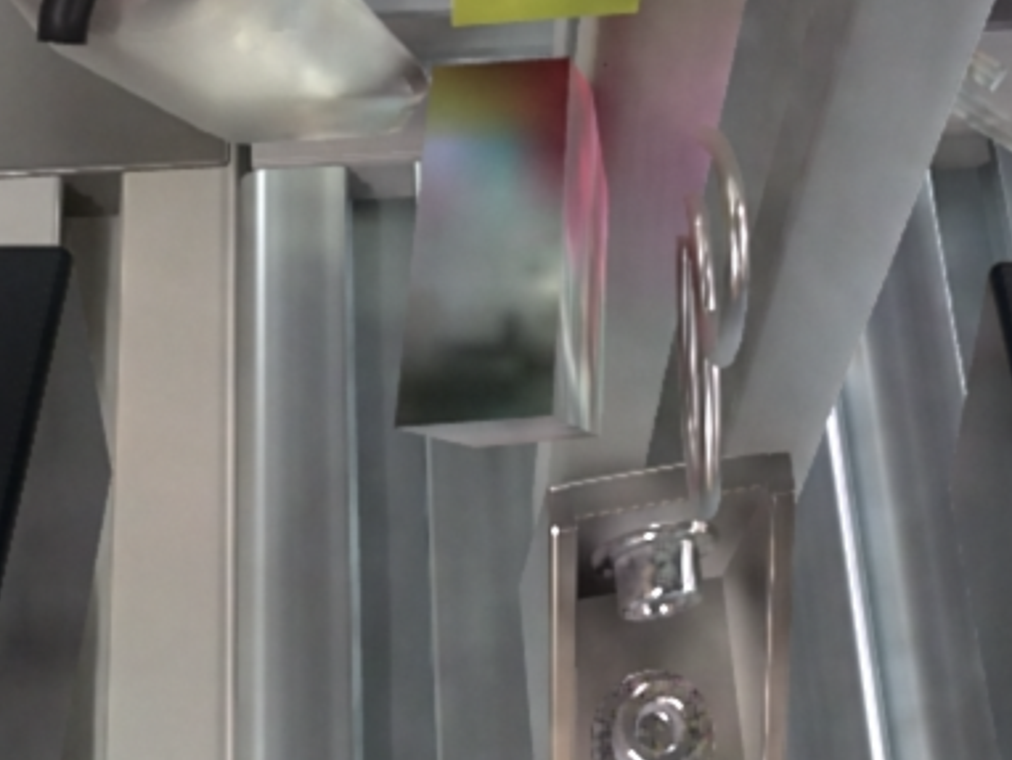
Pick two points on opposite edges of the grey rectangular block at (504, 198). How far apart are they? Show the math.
True size ≈ 2.7 cm
Edges: (497, 444), (509, 61)
Size in pixels = √((509 − 497)² + (444 − 61)²) = 383 px
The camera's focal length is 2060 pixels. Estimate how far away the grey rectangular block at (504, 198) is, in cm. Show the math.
Distance from the camera = focal length × true size / size in pixels = 2060 × 2.7 / 383 = 14.5 cm
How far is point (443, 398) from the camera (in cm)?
12.9
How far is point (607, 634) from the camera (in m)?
0.246
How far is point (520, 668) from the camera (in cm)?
25.1
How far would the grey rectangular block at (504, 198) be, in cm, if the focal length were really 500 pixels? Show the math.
Distance from the camera = focal length × true size / size in pixels = 500 × 2.7 / 383 = 3.5 cm
